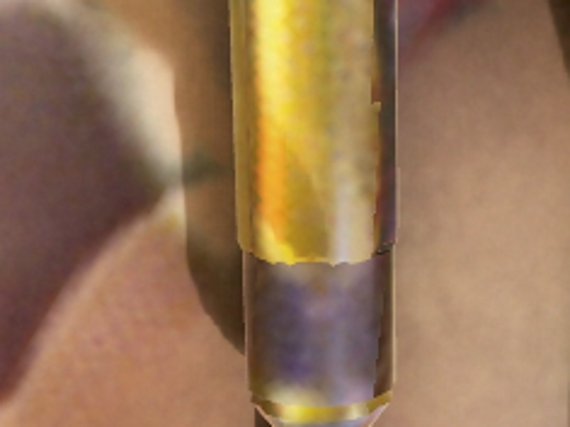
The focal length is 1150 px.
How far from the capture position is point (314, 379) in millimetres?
130

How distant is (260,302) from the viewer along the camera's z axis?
13.1 centimetres

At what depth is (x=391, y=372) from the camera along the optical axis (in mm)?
136

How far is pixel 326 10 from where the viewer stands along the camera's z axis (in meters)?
0.121

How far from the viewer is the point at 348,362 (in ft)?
0.426

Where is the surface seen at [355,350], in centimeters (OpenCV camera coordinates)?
(0.8, 1.5, 13.0)

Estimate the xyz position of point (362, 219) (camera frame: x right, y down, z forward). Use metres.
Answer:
(0.009, 0.001, 0.127)

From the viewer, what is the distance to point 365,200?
12.7cm

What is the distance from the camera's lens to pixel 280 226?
127 millimetres

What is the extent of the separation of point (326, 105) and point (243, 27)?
13 mm

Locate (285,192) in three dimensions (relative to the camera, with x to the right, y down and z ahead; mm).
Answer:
(0, -2, 125)

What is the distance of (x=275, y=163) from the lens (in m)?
0.125

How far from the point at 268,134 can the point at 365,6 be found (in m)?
0.017

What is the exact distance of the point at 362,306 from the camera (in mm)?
130
